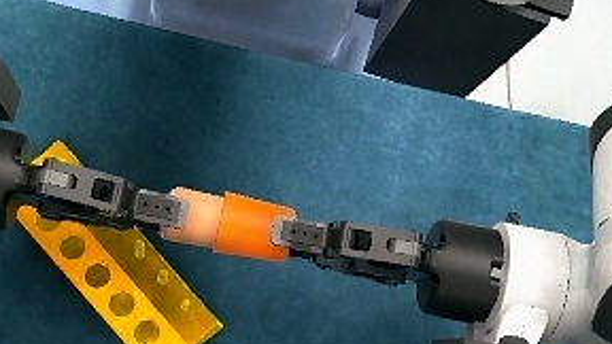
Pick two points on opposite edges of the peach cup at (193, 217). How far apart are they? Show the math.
Physical span ≈ 3.8 cm
Edge pixels: (188, 243), (199, 193)
Apparent span = √((199 - 188)² + (243 - 193)²) = 51 px
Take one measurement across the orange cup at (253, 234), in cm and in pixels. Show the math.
Physical span ≈ 4.3 cm
Edge pixels: (249, 256), (261, 199)
Apparent span = √((261 - 249)² + (256 - 199)²) = 58 px
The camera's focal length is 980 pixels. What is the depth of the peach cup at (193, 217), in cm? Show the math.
Distance = focal length · physical span / apparent span = 980 · 3.8 / 51 = 73.0 cm
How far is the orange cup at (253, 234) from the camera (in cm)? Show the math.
Distance = focal length · physical span / apparent span = 980 · 4.3 / 58 = 72.7 cm
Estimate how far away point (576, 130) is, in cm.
100.8
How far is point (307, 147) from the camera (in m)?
0.962
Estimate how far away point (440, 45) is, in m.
1.166
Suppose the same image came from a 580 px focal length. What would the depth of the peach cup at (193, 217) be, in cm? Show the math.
Distance = focal length · physical span / apparent span = 580 · 3.8 / 51 = 43.2 cm
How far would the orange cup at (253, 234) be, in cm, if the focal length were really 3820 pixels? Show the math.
Distance = focal length · physical span / apparent span = 3820 · 4.3 / 58 = 283.2 cm
